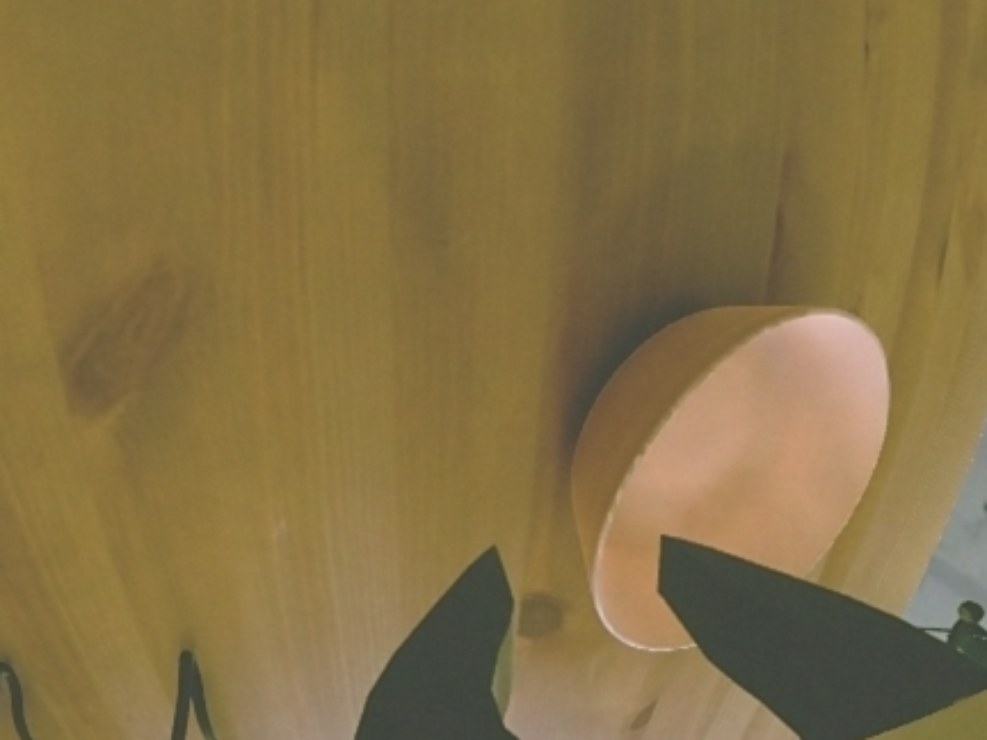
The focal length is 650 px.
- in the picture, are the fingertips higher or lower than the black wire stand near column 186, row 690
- higher
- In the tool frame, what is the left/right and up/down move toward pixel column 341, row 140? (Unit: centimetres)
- left by 5.6 centimetres; up by 10.2 centimetres
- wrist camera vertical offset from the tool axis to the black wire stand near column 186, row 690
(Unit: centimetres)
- down by 6.2 centimetres
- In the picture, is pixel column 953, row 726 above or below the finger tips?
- below
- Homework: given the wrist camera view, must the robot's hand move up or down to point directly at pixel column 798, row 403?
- up
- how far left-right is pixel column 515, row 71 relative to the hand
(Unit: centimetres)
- left by 1.1 centimetres
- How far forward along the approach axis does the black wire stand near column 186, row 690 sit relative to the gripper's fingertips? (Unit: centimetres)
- roughly 3.7 centimetres
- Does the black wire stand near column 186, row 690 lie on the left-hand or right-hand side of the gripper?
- left
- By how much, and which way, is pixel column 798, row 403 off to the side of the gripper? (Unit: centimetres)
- right by 11.1 centimetres
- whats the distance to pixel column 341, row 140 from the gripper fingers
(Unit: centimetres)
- roughly 11.8 centimetres
